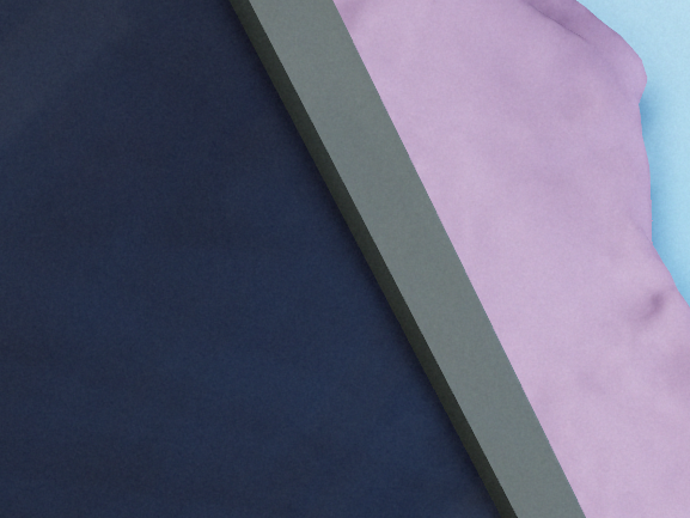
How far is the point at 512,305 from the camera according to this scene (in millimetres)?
579

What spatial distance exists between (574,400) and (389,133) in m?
0.208

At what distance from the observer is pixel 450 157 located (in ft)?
1.914

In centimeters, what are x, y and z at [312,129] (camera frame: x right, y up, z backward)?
(-0.5, 1.8, -36.7)

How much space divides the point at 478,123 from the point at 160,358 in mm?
243

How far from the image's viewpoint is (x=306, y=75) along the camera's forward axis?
36.2 centimetres

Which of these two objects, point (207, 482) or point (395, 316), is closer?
point (207, 482)

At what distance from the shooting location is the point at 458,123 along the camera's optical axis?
58.6 cm

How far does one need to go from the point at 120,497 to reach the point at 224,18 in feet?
0.219

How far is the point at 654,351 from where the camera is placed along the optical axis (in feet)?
1.943

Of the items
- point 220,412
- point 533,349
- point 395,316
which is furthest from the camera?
point 533,349

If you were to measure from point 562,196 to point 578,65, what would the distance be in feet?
0.121

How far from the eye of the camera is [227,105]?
0.356 meters

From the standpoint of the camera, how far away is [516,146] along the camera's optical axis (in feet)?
1.943

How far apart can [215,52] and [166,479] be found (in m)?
0.060

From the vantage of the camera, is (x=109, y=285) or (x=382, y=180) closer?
(x=109, y=285)

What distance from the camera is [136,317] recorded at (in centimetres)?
35.0

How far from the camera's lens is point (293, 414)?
1.250 ft

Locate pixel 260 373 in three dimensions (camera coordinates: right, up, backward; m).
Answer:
(-0.012, -0.017, -0.373)

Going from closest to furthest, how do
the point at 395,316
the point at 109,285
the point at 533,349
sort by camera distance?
the point at 109,285
the point at 395,316
the point at 533,349

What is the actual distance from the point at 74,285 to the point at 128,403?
0.022m

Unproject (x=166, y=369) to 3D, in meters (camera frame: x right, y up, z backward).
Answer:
(-0.025, -0.015, -0.357)

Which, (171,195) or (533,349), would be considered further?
(533,349)
